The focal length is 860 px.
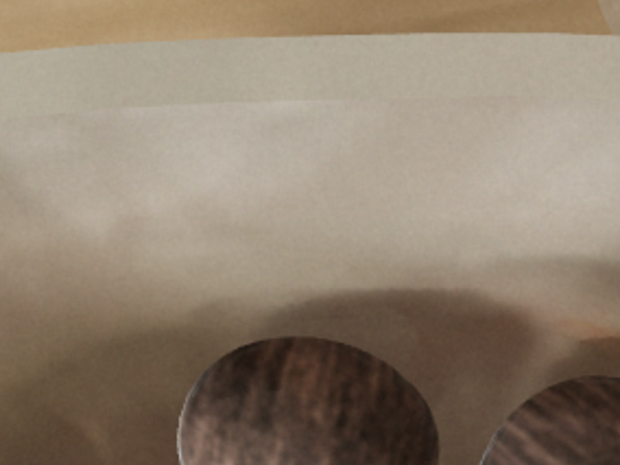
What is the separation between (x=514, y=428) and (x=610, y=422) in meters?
0.018

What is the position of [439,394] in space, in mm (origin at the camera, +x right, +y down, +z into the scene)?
(27, 34, 178)

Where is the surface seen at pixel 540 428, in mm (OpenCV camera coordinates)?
(42, 35, 151)

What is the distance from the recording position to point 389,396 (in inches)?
5.89

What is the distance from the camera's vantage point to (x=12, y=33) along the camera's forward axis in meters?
0.186

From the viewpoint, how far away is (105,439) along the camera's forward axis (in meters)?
0.178

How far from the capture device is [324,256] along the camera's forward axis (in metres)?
0.150

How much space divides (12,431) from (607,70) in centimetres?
13.6

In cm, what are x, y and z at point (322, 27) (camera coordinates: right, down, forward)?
(0.3, -4.4, 18.6)

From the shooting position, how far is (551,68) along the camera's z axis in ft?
0.307

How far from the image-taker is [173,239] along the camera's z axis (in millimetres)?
142

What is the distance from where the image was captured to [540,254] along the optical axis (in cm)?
14.7

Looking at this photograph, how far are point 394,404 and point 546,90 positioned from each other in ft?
0.238

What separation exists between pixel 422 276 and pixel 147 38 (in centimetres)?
8.0

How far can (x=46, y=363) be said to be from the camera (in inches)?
6.66

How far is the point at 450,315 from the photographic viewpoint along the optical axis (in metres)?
0.171
